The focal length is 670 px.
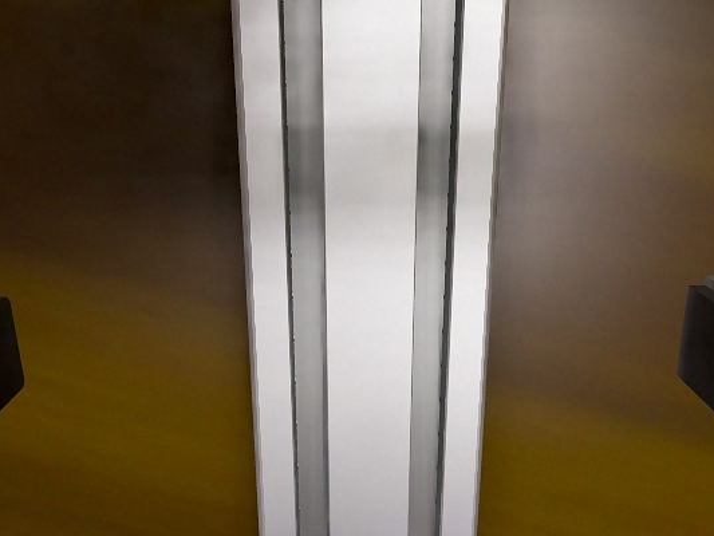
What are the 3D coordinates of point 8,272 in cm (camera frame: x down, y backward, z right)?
(0.1, -18.7, -9.7)

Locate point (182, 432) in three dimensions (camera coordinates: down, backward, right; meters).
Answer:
(0.050, -0.203, -0.053)

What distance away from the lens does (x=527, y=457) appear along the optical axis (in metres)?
0.208

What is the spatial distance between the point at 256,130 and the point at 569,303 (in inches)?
4.08

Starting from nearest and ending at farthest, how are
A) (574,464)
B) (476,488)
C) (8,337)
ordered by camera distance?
(8,337) < (476,488) < (574,464)

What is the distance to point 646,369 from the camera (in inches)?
7.88

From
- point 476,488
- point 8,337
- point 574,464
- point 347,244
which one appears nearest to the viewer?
point 8,337

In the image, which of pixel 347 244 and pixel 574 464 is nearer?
pixel 347 244

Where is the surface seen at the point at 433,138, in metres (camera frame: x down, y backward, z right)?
(-0.031, -0.158, 0.018)

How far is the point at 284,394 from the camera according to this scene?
0.167 metres

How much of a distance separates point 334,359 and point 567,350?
0.076 m

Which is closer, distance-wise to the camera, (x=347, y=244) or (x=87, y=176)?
(x=347, y=244)

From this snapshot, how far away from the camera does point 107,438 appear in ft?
0.667

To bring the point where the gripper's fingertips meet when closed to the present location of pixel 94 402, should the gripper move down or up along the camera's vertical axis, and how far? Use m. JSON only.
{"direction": "down", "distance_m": 0.032}

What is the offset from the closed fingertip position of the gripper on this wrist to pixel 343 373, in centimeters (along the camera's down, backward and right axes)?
(1.8, -8.2, -0.2)

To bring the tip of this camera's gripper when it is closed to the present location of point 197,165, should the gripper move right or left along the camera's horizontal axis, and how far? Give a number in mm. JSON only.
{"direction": "left", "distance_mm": 42}

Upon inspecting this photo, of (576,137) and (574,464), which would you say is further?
(574,464)

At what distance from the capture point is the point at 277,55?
0.471 ft

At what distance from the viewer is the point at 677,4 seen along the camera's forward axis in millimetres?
170

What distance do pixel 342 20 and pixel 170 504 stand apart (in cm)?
15.4

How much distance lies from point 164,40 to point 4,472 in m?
0.139

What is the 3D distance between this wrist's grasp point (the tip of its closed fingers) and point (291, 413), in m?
0.091

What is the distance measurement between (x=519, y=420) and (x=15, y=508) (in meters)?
0.159

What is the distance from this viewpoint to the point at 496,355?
0.649 feet

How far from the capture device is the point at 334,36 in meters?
0.143

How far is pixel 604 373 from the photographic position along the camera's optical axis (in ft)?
0.657

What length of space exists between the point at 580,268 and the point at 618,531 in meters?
0.092
